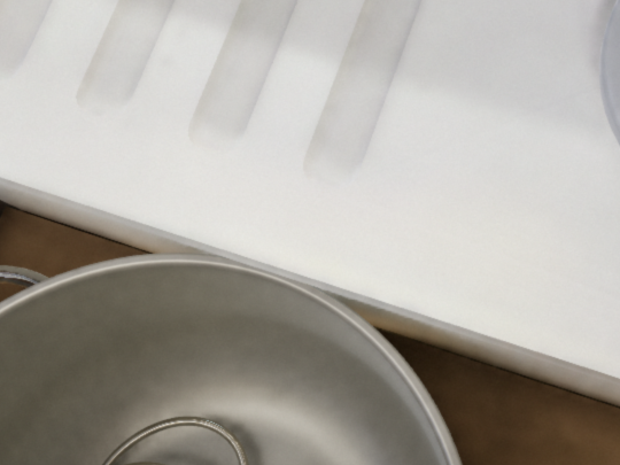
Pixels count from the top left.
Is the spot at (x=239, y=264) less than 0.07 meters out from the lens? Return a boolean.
false

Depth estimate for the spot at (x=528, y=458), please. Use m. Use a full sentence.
The picture puts the spot at (x=528, y=458) at a depth of 0.214 meters.

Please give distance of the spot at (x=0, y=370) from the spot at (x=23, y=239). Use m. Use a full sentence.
Measured point to point, the spot at (x=0, y=370) and the spot at (x=23, y=239) are 0.065 meters apart.

